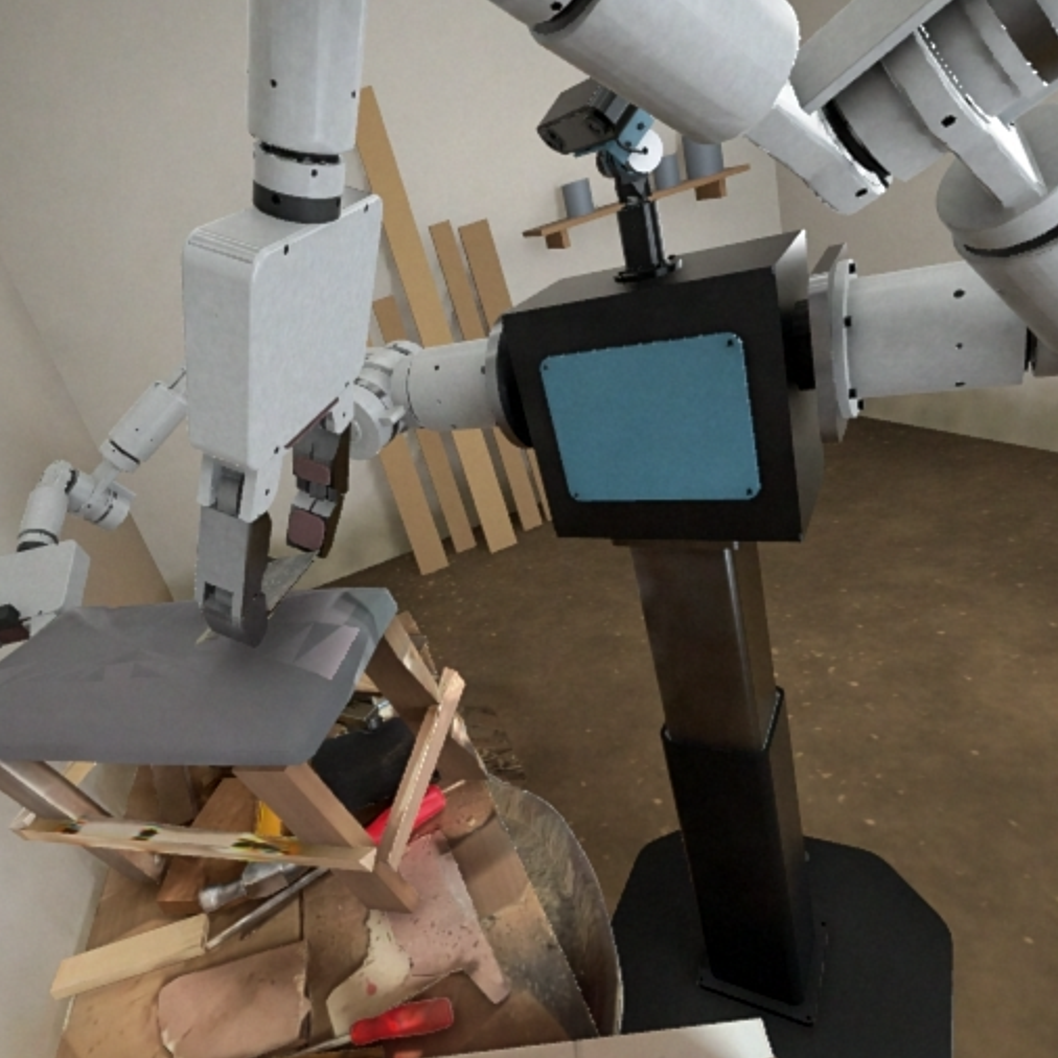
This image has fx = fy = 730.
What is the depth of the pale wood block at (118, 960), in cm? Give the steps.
Physical span ≈ 15.3 cm
Opposite edges: (52, 983), (208, 931)
Apparent span = √((208 - 52)² + (983 - 931)²) = 164 px
Depth = focal length × physical span / apparent span = 730 × 15.3 / 164 = 68.1 cm
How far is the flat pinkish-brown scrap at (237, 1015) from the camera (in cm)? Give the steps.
Physical span ≈ 12.7 cm
Opposite edges: (163, 1039), (309, 993)
Apparent span = √((309 - 163)² + (1039 - 993)²) = 153 px
Depth = focal length × physical span / apparent span = 730 × 12.7 / 153 = 60.6 cm
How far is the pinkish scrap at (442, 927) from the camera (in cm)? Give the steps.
Physical span ≈ 7.2 cm
Opposite edges: (399, 946), (476, 913)
Apparent span = √((476 - 399)² + (946 - 913)²) = 84 px
Depth = focal length × physical span / apparent span = 730 × 7.2 / 84 = 62.6 cm
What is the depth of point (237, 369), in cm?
36.8
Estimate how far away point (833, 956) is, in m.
1.183
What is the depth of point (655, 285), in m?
0.706
